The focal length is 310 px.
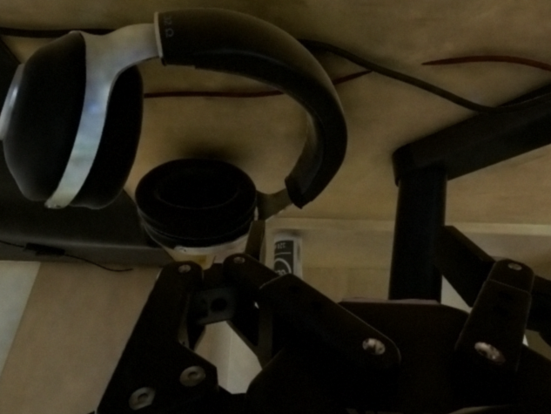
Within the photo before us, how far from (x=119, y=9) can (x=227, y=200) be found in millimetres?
168

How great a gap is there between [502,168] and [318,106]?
25.0 centimetres

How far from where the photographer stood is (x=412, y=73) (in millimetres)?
212

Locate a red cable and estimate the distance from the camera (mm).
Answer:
(527, 61), 188 mm

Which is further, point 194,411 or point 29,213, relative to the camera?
point 29,213

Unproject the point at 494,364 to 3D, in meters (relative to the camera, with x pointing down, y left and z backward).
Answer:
(0.034, -0.048, -0.068)

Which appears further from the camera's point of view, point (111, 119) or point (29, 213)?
point (29, 213)

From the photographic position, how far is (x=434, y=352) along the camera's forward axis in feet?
0.26

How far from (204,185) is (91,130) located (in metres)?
0.16

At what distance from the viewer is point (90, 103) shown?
15.0 centimetres

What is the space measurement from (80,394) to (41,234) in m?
0.30

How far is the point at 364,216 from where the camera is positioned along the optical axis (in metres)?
0.44

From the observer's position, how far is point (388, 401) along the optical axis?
6.7 cm

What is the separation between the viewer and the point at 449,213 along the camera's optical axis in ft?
1.39

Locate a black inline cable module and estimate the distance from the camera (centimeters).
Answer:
(50, 252), 54.6 centimeters

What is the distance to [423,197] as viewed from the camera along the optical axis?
0.856 feet

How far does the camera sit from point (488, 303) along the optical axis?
0.09 metres

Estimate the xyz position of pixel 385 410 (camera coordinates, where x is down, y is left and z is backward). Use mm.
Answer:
(42, -23, -65)

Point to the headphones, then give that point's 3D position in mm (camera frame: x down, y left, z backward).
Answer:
[83, 151], at (-28, 94, -155)

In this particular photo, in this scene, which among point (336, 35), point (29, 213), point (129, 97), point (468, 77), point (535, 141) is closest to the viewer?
point (129, 97)
